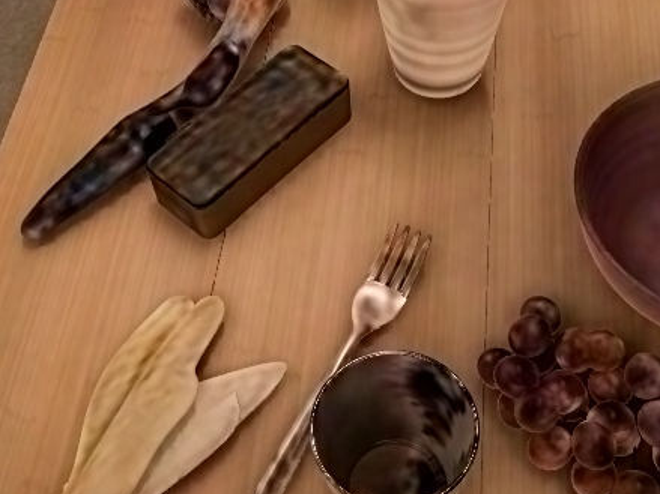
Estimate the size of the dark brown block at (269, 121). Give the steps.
Physical span ≈ 12.7 cm
Edges: (168, 210), (332, 67)
Span in pixels = √((332 − 168)² + (210 − 67)²) = 218 px
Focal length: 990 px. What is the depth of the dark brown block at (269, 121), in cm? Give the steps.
Depth = focal length × physical span ÷ span in pixels = 990 × 12.7 ÷ 218 = 57.7 cm
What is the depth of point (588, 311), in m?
0.520
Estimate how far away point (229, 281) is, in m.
0.543
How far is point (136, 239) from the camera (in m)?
0.562
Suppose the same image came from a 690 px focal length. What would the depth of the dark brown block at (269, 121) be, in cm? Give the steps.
Depth = focal length × physical span ÷ span in pixels = 690 × 12.7 ÷ 218 = 40.2 cm
